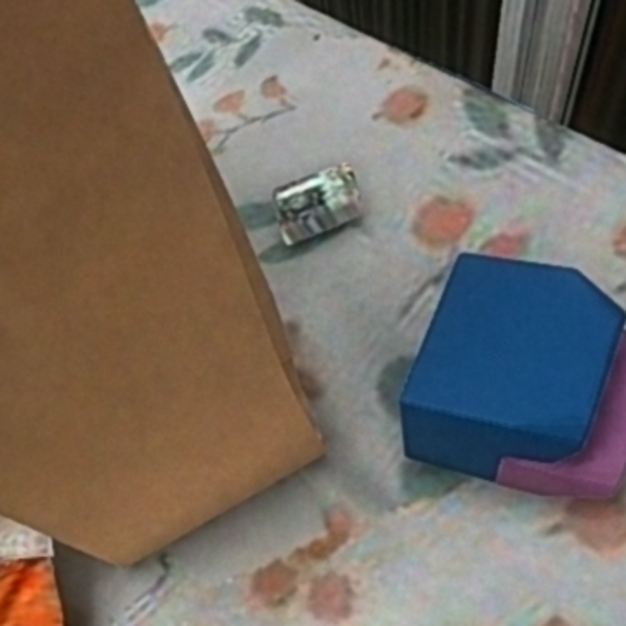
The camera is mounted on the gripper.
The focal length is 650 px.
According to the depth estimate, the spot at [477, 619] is 23.8 centimetres from the camera.
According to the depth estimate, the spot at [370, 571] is 25.2 centimetres from the camera.
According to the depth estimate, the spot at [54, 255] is 14.4 centimetres from the camera.
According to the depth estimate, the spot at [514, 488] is 25.9 centimetres from the camera.
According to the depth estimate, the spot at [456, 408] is 22.5 centimetres from the camera.
